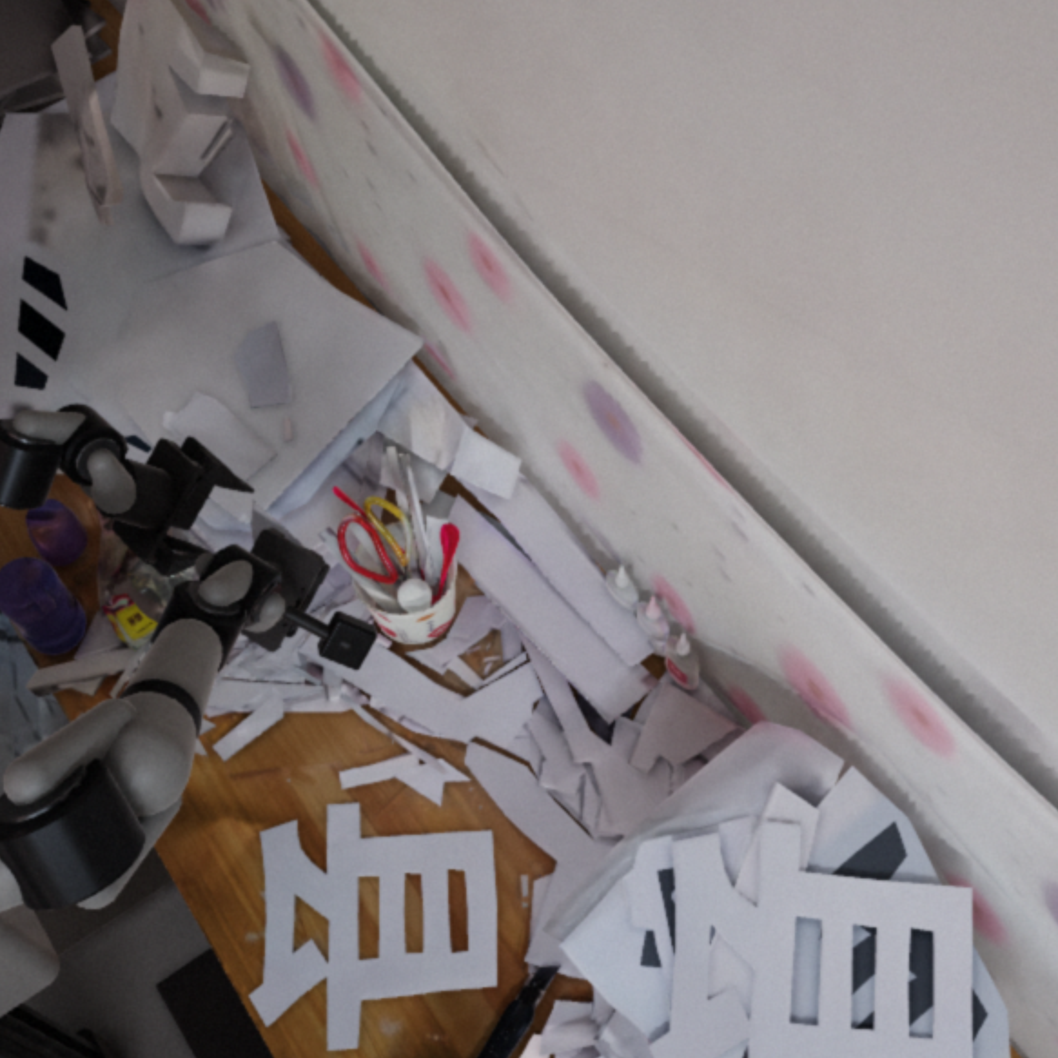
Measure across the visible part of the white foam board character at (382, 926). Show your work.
Actual size ≈ 24.4 cm
Edges: (267, 926), (496, 926)
Apparent size = 496 − 267 = 229 px
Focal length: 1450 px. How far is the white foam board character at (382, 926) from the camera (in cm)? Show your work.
Depth = focal length × actual size / apparent size = 1450 × 24.4 / 229 = 154.5 cm
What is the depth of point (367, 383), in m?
1.778
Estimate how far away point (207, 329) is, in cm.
186.2
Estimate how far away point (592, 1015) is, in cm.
145.6
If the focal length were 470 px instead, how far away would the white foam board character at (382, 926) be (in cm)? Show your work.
Depth = focal length × actual size / apparent size = 470 × 24.4 / 229 = 50.1 cm
